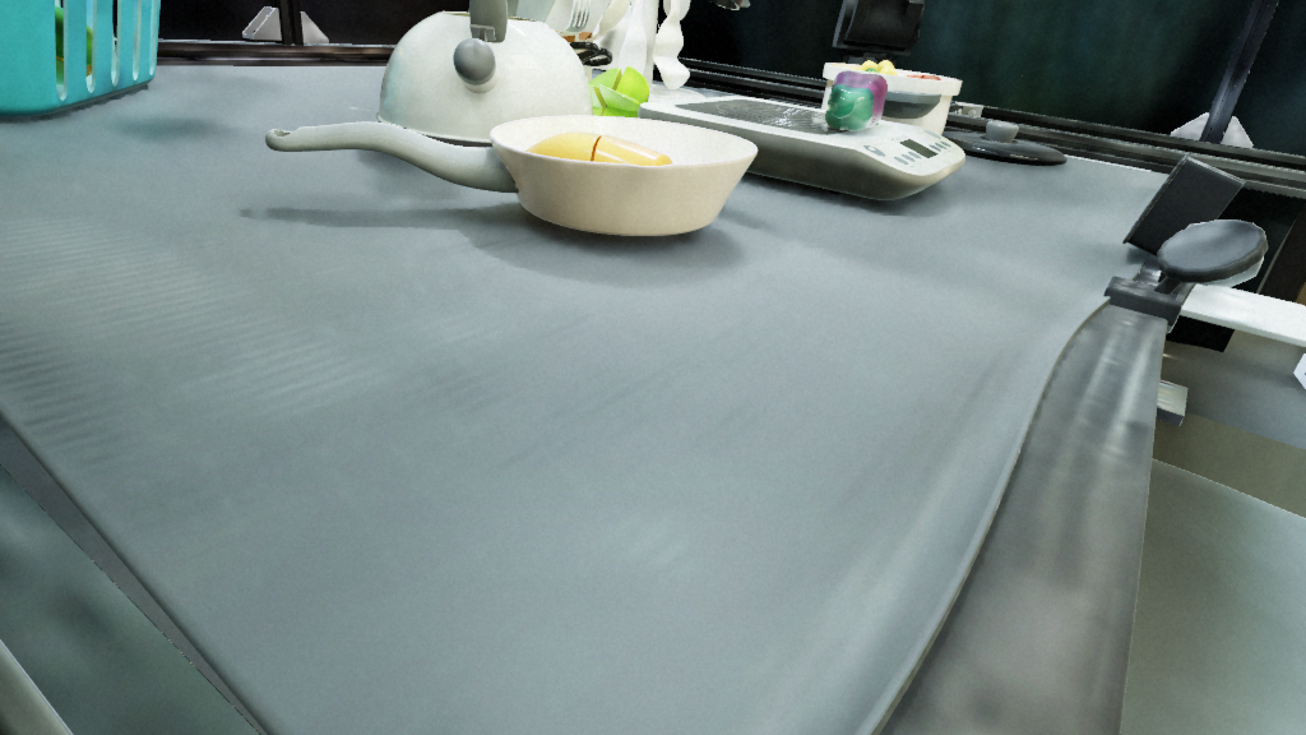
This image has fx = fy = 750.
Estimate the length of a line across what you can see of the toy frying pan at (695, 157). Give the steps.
Actual span ≈ 18.8 cm
Edge pixels: (266, 143), (735, 186)
Apparent span = sqrt((735 - 266)^2 + (186 - 143)^2) = 471 px
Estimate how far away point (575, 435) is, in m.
0.173
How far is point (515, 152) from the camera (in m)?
0.289
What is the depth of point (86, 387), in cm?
17.0
